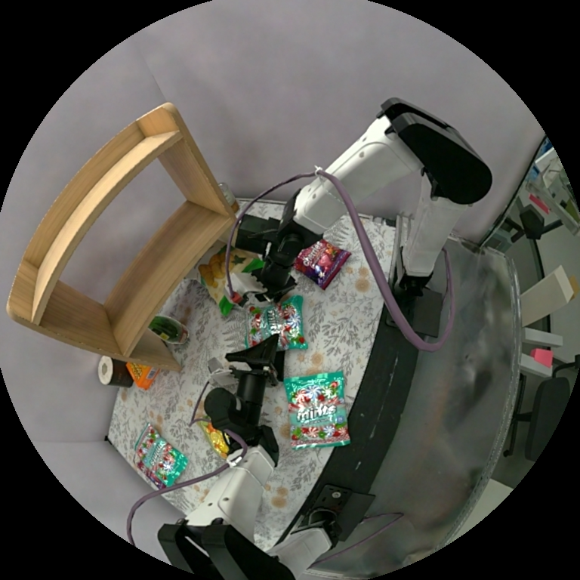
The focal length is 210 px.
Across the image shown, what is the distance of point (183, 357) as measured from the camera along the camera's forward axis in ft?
1.721

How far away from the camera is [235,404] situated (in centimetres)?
28.9

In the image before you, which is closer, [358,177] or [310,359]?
[358,177]

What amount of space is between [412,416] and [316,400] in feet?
0.787

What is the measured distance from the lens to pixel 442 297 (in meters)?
0.461

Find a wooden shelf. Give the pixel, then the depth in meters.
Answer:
(211, 217), 0.417 meters

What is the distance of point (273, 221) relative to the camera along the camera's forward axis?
1.161 ft

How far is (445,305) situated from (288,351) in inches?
17.33

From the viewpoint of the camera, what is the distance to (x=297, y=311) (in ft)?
1.609

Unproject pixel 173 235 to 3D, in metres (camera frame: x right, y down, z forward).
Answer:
(-0.276, -0.130, 0.425)

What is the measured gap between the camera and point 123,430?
0.442 meters

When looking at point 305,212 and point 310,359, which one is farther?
point 310,359

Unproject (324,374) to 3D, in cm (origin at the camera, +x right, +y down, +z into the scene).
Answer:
(7.7, 19.0, 43.2)

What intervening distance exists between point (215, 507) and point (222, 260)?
20.76 inches

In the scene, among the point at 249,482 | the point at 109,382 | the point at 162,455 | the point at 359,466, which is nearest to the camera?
the point at 249,482

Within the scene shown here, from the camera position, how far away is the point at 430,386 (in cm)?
38.0

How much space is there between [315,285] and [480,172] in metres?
0.455

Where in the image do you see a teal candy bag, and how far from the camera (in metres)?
[171, 461], 0.375 metres

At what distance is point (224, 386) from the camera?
1.550 feet
